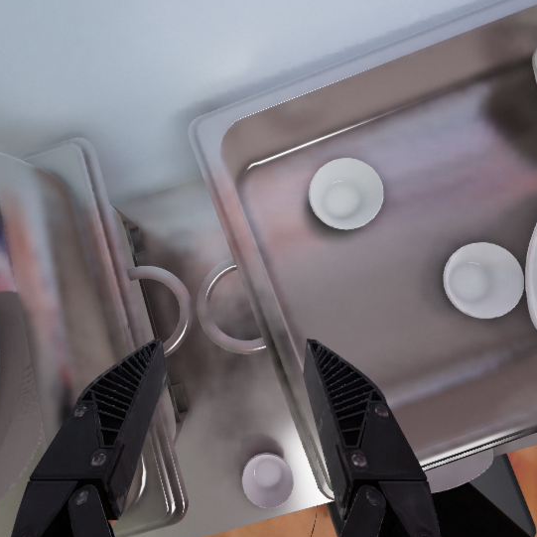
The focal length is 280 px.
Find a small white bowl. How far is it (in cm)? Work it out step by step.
Location: (338, 192)
Endpoints: (320, 219), (372, 167)
Size in pixels = √((372 − 320)² + (219 − 167)²) = 74 px
Actual size ≈ 7.1 cm
Depth = focal length × actual size ÷ size in pixels = 280 × 7.1 ÷ 74 = 26.9 cm
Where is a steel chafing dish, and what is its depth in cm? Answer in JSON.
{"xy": [132, 316], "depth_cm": 23.5}
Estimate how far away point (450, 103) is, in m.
0.301
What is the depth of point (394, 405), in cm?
27.4
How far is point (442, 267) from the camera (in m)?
0.289
